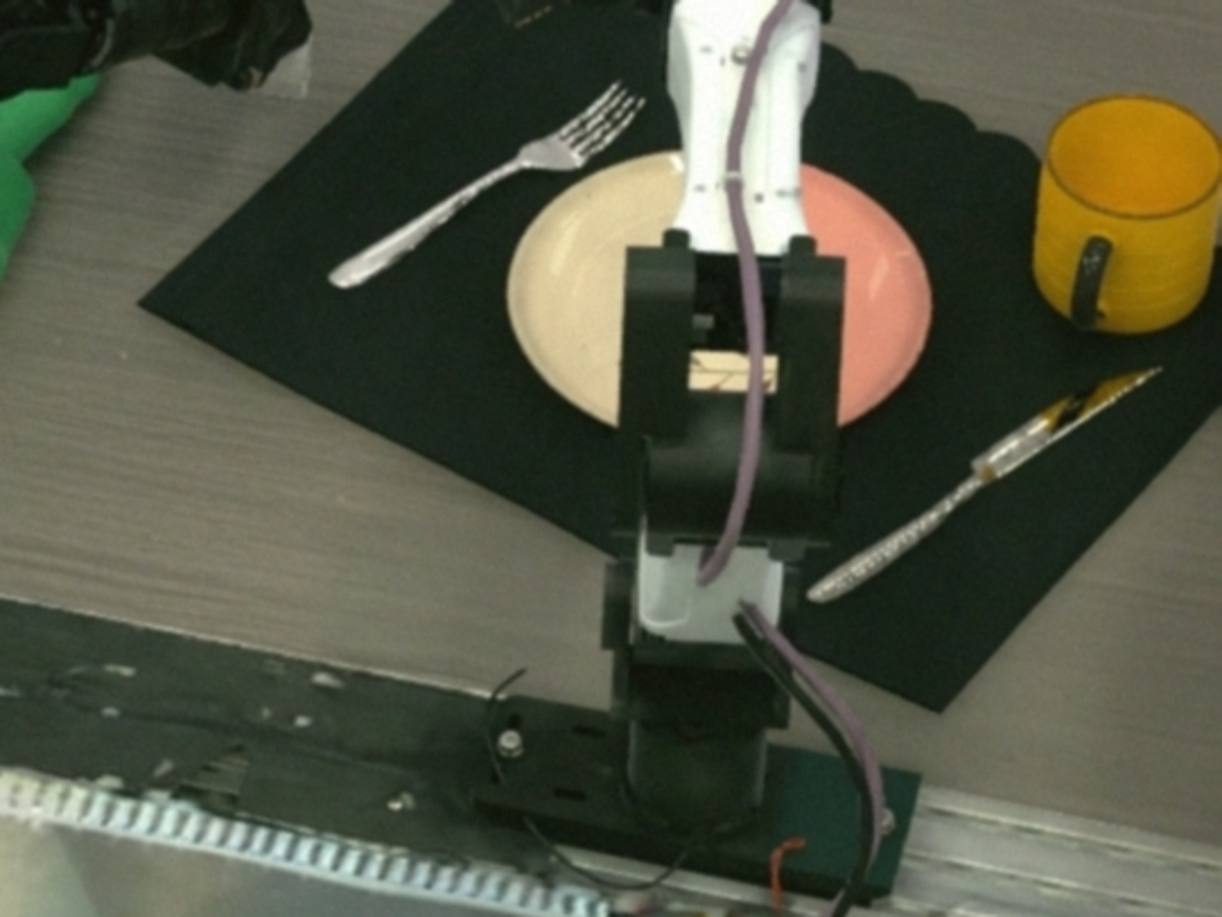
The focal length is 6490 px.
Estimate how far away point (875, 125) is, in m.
3.333
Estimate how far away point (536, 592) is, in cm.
311.4
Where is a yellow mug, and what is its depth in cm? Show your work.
Pixel: (1150, 163)
Edges: (1114, 332), (1142, 95)
Apparent size = sqrt((1142 - 1114)**2 + (332 - 95)**2) = 239 px
True size ~ 11.9 cm
Depth = focal length * true size / apparent size = 6490 * 11.9 / 239 = 323.1 cm
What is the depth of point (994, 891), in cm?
298.5
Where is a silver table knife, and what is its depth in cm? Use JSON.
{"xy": [1010, 448], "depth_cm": 317.5}
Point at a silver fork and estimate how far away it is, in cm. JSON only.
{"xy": [389, 249], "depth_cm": 326.4}
